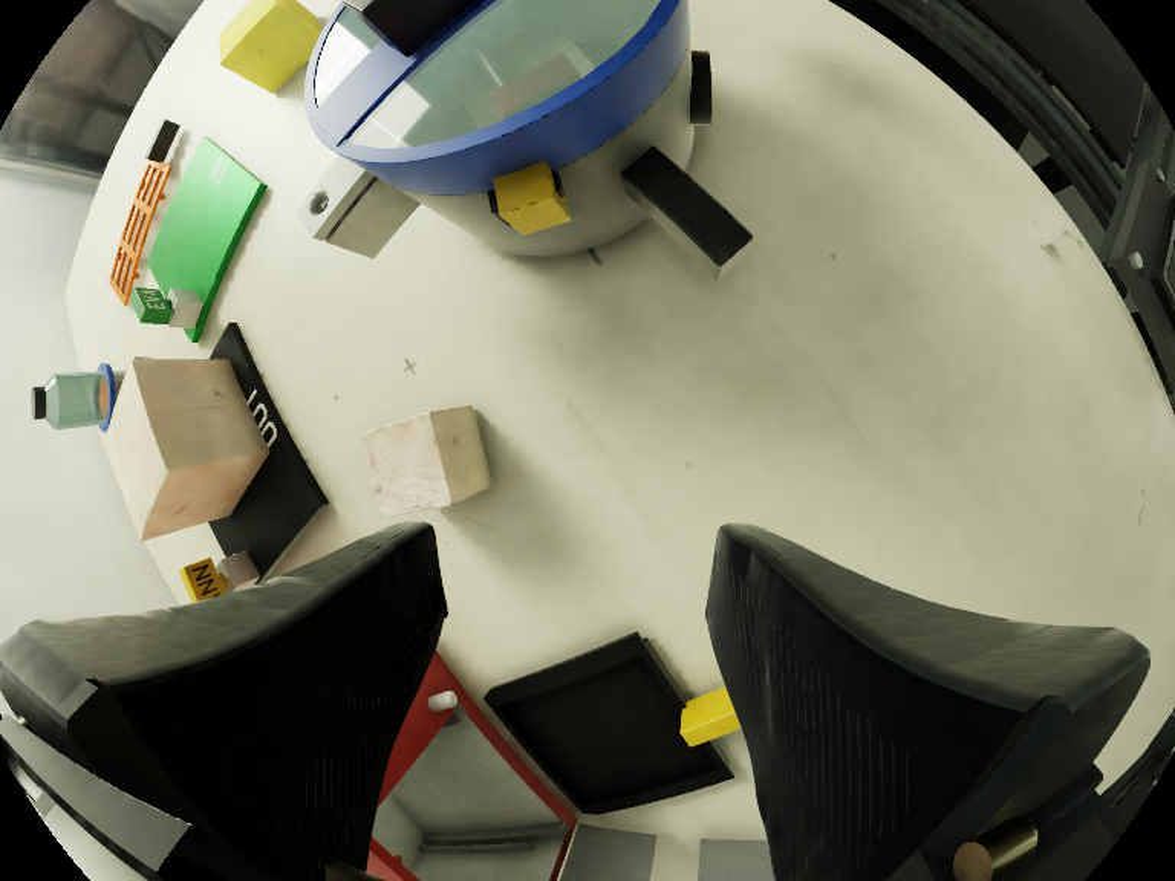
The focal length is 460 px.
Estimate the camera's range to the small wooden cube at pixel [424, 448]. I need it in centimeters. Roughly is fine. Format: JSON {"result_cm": 18}
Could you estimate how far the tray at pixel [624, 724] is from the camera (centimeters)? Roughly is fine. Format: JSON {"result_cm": 21}
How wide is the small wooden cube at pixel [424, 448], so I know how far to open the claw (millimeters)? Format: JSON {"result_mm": 38}
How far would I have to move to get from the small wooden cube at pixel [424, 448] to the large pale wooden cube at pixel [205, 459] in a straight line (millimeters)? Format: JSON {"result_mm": 145}
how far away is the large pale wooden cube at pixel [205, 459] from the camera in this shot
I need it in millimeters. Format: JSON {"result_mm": 190}
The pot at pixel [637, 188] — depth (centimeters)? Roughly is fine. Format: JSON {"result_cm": 13}
